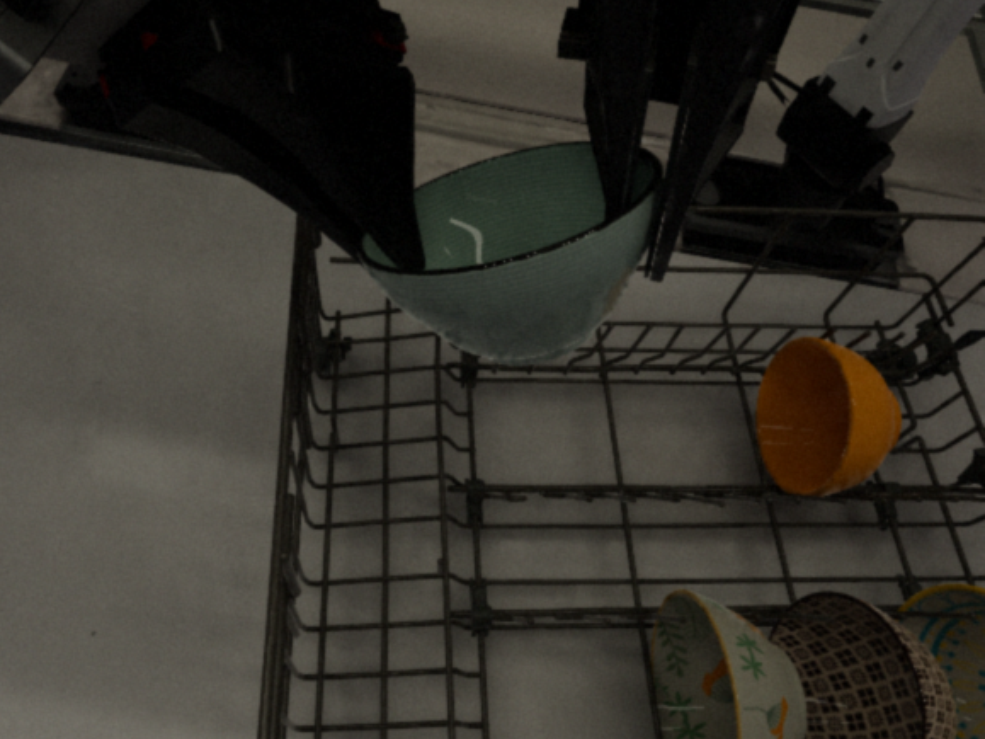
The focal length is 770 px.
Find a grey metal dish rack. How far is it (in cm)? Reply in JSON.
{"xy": [892, 370], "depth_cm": 61.7}
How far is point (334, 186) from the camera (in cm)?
28.4
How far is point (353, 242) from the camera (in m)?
0.304
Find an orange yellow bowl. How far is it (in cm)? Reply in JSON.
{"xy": [800, 440], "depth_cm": 58.2}
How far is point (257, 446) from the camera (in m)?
0.600
